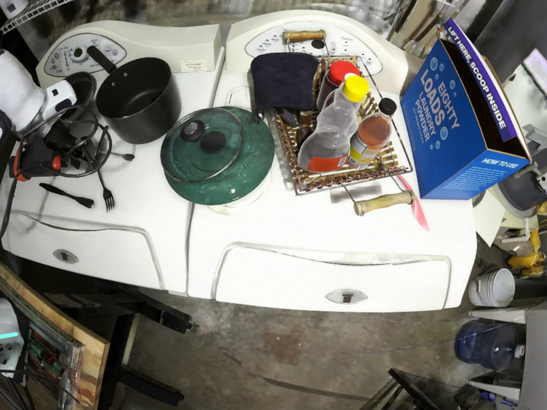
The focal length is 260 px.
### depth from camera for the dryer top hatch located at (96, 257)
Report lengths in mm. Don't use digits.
Five hundred twenty-two millimetres

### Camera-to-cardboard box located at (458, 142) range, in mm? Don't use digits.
Three hundred ninety-seven millimetres

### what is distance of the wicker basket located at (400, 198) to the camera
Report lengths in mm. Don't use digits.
Three hundred eighty-six millimetres

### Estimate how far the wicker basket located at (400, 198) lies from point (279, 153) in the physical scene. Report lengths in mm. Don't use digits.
Two hundred seventy-three millimetres

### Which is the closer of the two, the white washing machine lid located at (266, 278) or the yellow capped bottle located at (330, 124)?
The yellow capped bottle

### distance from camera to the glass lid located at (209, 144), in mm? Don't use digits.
Four hundred ninety-four millimetres

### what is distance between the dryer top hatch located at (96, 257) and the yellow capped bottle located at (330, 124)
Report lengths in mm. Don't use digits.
Five hundred seventy-eight millimetres

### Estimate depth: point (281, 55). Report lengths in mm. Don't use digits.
Five hundred seventeen millimetres

